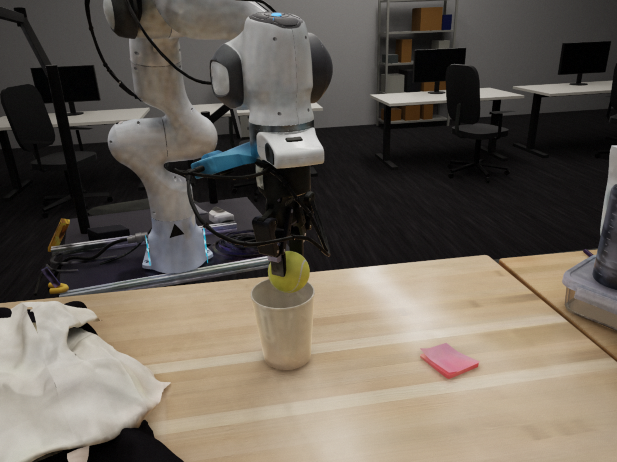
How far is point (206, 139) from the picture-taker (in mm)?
1195

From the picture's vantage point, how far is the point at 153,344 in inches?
33.45

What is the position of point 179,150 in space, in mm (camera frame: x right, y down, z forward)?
(-309, -192, 1179)

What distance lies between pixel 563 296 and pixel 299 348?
1.839 feet

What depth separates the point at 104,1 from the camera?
0.911 meters

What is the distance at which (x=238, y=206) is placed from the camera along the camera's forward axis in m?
1.763

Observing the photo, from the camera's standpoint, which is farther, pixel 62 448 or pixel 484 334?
pixel 484 334

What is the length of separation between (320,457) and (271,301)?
270mm

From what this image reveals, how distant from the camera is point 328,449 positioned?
0.633 metres

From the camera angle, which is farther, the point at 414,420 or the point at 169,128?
the point at 169,128

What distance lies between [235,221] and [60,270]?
0.549 m

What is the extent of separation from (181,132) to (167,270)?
35.9 centimetres

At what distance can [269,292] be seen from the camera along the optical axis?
0.811 metres

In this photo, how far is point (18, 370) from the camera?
664 mm

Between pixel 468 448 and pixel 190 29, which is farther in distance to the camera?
pixel 190 29

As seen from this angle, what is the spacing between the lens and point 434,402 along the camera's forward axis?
70.8cm

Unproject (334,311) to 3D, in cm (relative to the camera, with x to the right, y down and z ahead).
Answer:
(5.0, 15.3, 93.6)
